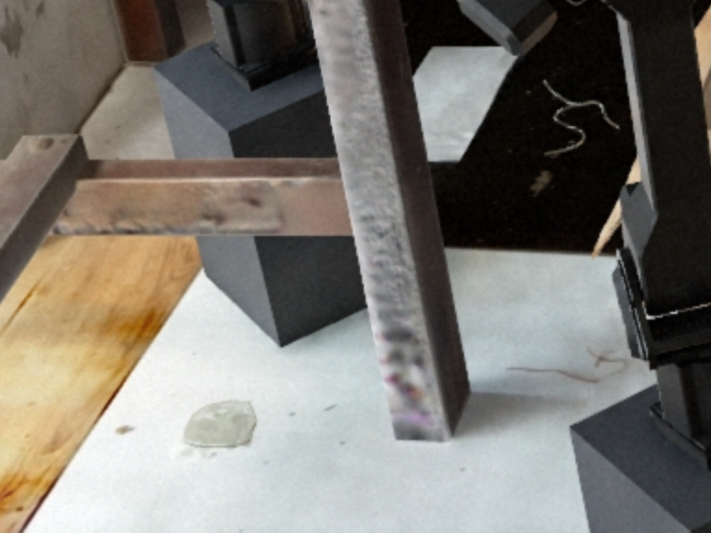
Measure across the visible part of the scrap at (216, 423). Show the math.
Actual size ≈ 5.5 cm
Endpoints: (187, 423), (256, 423)
Size in the image = 256 - 187 = 69 px
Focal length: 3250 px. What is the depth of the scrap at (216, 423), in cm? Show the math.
Distance = focal length * actual size / size in the image = 3250 * 5.5 / 69 = 259.1 cm
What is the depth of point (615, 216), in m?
2.488
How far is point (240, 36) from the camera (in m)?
2.529
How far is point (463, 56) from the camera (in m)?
2.926
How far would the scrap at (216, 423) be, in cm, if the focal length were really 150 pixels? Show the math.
Distance = focal length * actual size / size in the image = 150 * 5.5 / 69 = 12.0 cm
